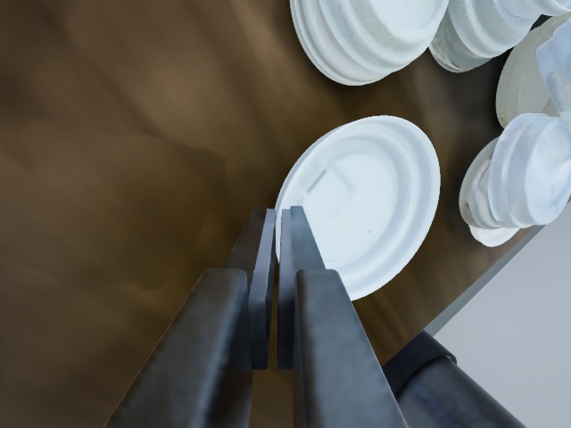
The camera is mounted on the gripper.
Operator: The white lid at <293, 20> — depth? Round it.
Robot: 12 cm
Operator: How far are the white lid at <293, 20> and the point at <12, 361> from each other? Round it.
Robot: 23 cm
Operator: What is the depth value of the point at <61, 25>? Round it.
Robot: 10 cm
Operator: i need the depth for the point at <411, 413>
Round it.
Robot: 40 cm
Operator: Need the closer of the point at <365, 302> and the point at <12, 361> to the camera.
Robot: the point at <12, 361>
